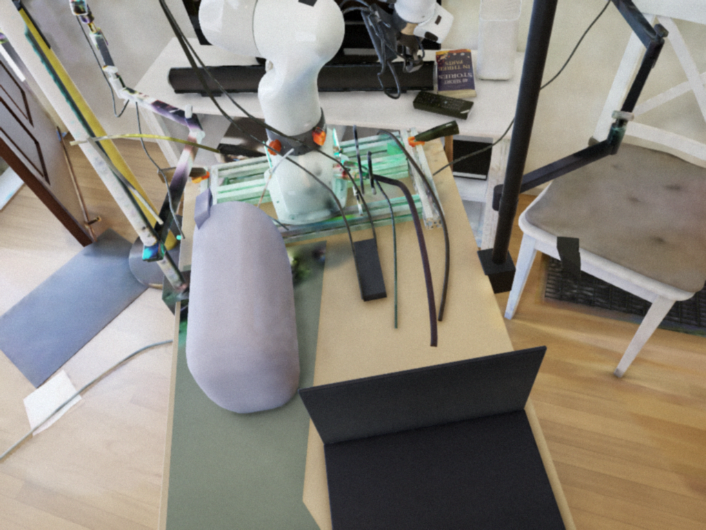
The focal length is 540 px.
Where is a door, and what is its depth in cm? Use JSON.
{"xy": [23, 147], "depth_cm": 191.6}
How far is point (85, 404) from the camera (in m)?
1.80
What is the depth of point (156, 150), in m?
2.53
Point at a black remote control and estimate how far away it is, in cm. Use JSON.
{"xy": [449, 108], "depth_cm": 144.8}
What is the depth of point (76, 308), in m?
2.04
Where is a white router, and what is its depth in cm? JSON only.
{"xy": [492, 19], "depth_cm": 138.7}
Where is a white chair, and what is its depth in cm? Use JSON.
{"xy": [662, 297], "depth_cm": 130.2}
